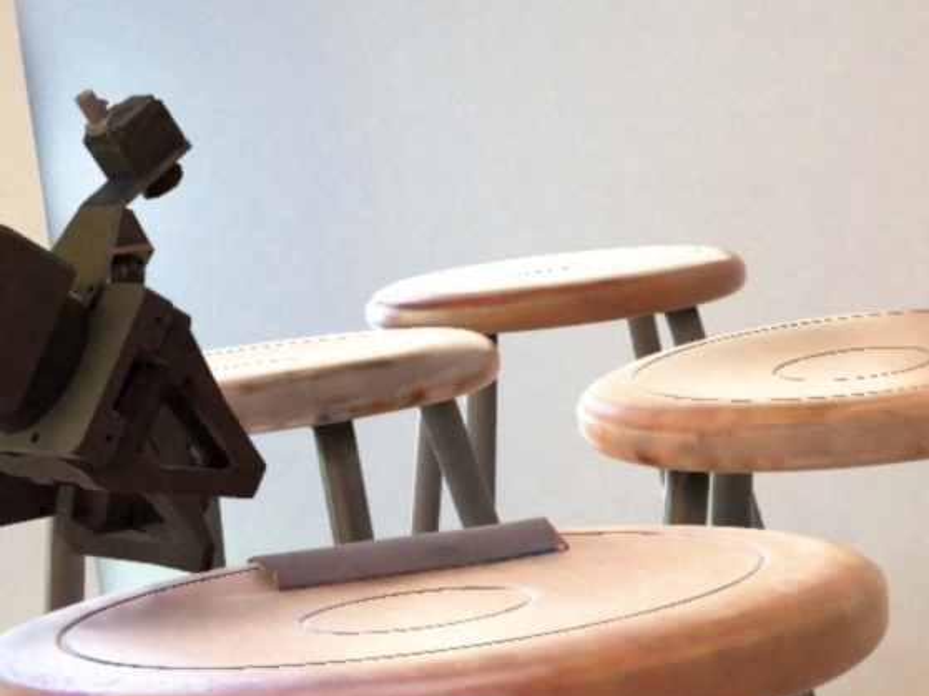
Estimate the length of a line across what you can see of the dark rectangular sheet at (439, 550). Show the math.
Actual size ≈ 11.3 cm
Endpoints: (274, 573), (560, 534)
Size in pixels = sqrt((560 - 274)^2 + (573 - 534)^2) = 289 px
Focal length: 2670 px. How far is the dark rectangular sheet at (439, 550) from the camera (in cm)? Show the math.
Distance from the camera = focal length * actual size / size in pixels = 2670 * 11.3 / 289 = 104.4 cm
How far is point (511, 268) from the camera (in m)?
2.251
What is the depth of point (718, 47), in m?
2.846
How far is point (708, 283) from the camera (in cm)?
208.2
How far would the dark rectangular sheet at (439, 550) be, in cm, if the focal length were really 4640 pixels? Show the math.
Distance from the camera = focal length * actual size / size in pixels = 4640 * 11.3 / 289 = 181.4 cm
